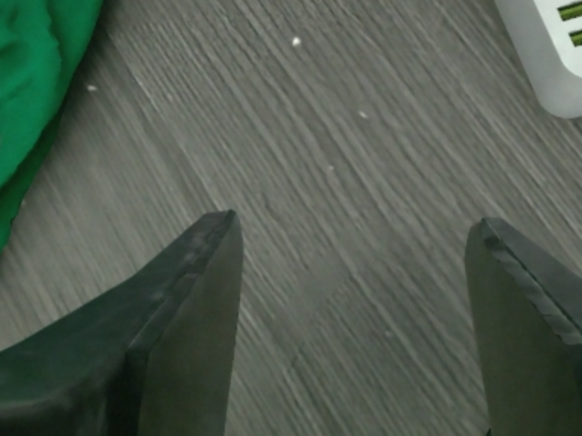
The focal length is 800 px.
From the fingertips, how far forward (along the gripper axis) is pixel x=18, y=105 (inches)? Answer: 3.6 inches
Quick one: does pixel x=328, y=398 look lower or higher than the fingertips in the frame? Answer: lower
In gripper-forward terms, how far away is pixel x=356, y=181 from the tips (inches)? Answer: 3.2 inches
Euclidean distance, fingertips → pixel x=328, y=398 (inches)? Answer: 4.8 inches
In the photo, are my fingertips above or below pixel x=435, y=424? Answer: above
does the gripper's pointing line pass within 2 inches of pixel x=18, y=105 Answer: no
